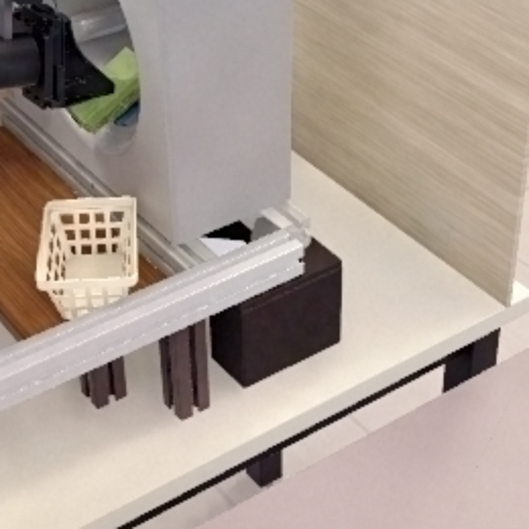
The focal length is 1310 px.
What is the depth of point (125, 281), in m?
1.326
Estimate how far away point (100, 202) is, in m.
1.440
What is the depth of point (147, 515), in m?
1.431
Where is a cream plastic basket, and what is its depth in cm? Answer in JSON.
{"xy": [86, 275], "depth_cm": 142.8}
